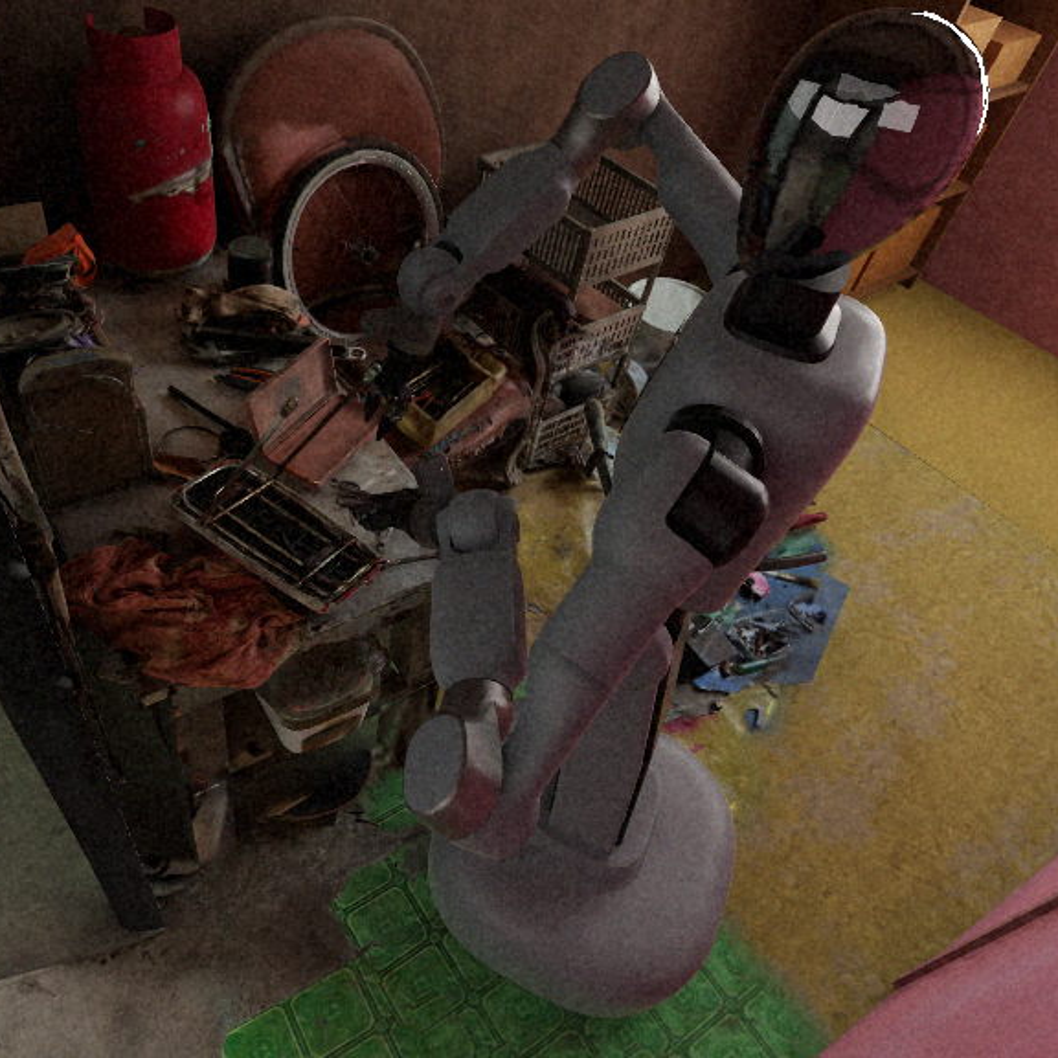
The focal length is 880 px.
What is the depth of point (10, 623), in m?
0.924
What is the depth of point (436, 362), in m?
2.291
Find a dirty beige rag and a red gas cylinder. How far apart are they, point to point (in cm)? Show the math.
Dirty beige rag: pixel (276, 300), depth ~ 184.5 cm
Red gas cylinder: pixel (151, 171), depth ~ 174.6 cm
Gap across the image ~ 32.7 cm
Depth gap = 184.5 - 174.6 = 9.9 cm
Total distance = sqrt(gap across the image**2 + depth gap**2) = sqrt(32.7**2 + 9.9**2) = 34.2 cm
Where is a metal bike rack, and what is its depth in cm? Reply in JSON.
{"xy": [270, 540], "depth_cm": 139.1}
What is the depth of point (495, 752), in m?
0.806
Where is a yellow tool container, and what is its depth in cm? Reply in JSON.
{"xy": [461, 351], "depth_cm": 220.8}
